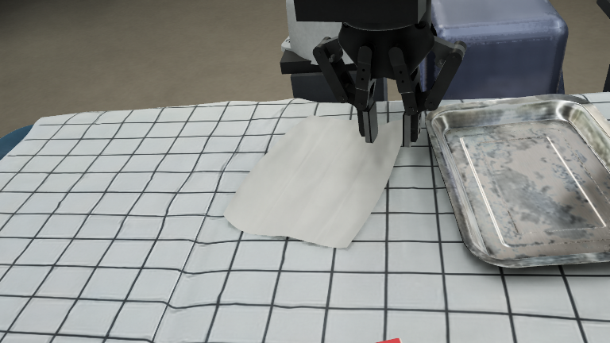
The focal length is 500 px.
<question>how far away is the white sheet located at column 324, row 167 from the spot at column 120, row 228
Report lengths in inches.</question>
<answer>9.0</answer>
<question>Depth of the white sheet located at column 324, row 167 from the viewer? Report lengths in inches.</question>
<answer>22.3</answer>
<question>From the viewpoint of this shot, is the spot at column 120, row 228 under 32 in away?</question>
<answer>yes</answer>
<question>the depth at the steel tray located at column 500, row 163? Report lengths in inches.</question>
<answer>20.9</answer>
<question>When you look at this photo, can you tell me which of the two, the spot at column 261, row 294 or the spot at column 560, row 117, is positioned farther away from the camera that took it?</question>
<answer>spot at column 560, row 117</answer>
